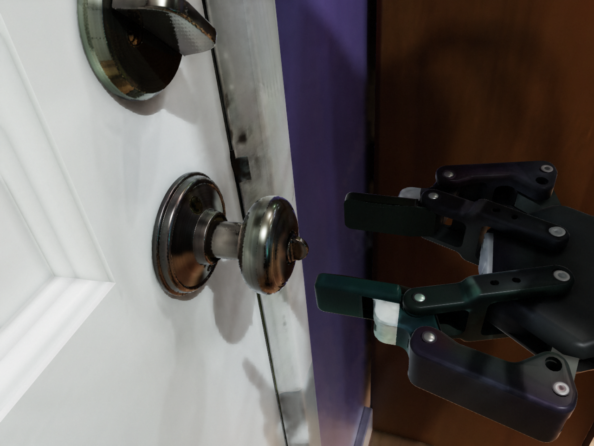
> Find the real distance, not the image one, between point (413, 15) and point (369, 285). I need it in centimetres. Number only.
44.3
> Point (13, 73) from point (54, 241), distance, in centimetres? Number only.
6.9
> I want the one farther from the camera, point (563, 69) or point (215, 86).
point (563, 69)
